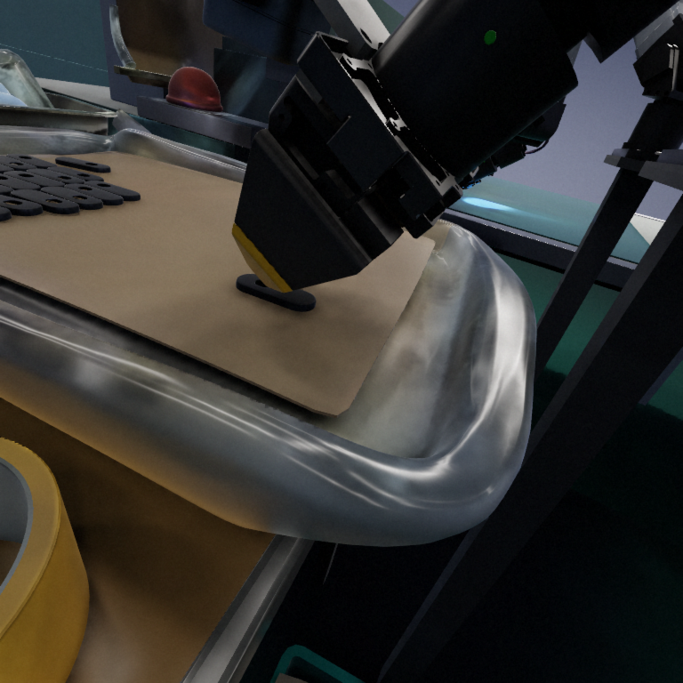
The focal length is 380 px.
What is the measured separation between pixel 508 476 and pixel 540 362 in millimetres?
677

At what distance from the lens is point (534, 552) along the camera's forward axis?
0.991 m

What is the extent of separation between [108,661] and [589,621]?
111.9 centimetres

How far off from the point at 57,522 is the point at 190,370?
0.253 feet

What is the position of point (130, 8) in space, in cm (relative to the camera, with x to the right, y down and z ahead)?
(-30.2, -47.6, 54.7)

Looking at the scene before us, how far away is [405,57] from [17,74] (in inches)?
21.39

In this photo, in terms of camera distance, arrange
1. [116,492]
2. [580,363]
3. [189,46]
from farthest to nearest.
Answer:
1. [189,46]
2. [580,363]
3. [116,492]

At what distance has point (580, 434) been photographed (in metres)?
0.325

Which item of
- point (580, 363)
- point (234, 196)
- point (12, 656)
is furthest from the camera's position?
point (234, 196)

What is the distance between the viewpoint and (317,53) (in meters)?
0.109

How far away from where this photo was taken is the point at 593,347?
1.020 ft

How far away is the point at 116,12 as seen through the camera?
52.1cm

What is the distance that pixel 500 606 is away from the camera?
86.3cm

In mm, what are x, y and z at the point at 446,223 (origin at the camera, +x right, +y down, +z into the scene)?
(108, -120, 391)

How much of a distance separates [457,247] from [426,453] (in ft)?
0.904

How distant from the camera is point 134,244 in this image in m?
0.248

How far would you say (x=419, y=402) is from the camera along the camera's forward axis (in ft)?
0.598

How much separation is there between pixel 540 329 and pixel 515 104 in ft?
2.120

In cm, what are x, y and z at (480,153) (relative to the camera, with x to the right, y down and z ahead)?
(5.0, -6.8, 13.8)

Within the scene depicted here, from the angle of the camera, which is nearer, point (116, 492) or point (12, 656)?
point (12, 656)

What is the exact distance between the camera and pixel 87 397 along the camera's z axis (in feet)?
0.388

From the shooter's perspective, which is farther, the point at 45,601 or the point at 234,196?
the point at 234,196

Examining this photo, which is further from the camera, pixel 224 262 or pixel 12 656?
pixel 224 262
